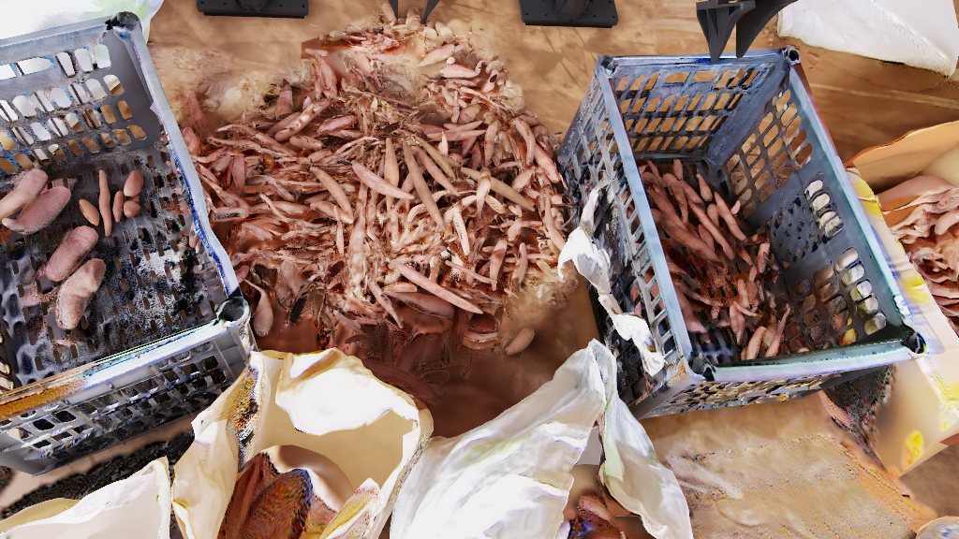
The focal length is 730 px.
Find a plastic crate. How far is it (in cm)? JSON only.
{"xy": [142, 99], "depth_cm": 110.7}
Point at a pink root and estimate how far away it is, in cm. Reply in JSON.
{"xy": [26, 198], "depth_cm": 109.3}
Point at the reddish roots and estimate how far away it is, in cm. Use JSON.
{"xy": [725, 236], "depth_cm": 122.9}
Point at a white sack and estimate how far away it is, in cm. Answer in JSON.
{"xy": [553, 434], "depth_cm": 85.5}
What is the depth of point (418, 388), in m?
1.060
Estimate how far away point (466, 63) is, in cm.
138.4
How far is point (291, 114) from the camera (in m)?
1.212
